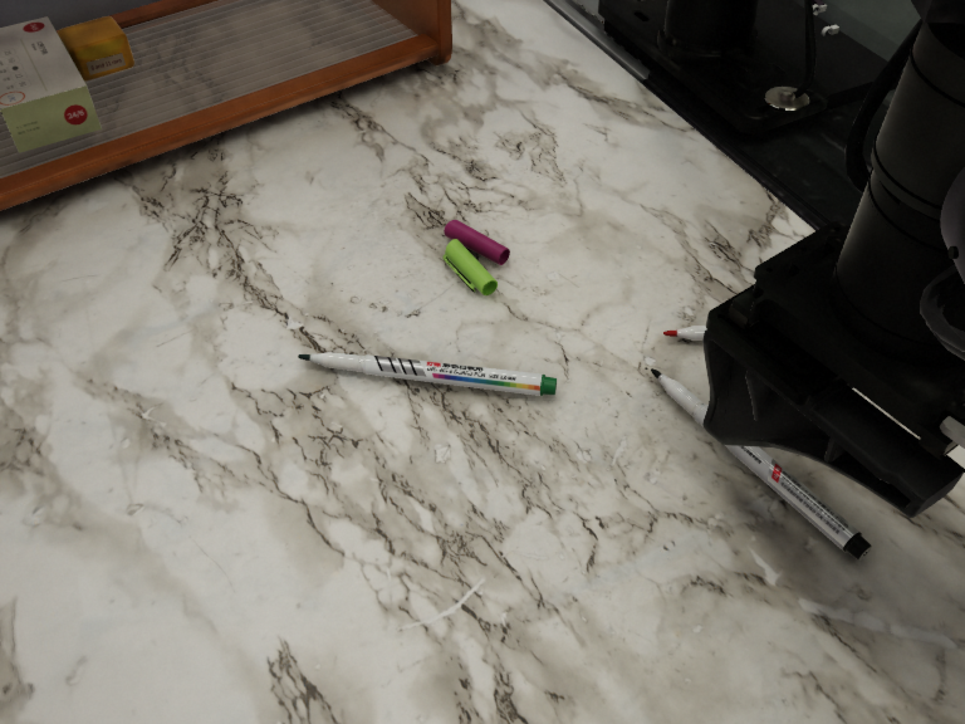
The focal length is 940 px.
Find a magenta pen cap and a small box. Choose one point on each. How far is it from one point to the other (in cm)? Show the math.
Magenta pen cap: pixel (489, 249), depth: about 54.9 cm
Small box: pixel (63, 103), depth: about 60.0 cm
Difference across the image: about 28.9 cm
Depth difference = 60.0 - 54.9 = 5.1 cm
Straight-line distance = sqrt(difference across the image^2 + depth difference^2) = sqrt(28.9^2 + 5.1^2) = 29.3 cm
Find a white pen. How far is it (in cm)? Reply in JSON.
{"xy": [817, 512], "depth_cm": 42.1}
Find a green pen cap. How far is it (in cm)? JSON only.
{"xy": [465, 264], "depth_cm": 53.8}
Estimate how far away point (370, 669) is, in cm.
38.4
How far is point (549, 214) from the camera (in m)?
0.587
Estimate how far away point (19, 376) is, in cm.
49.7
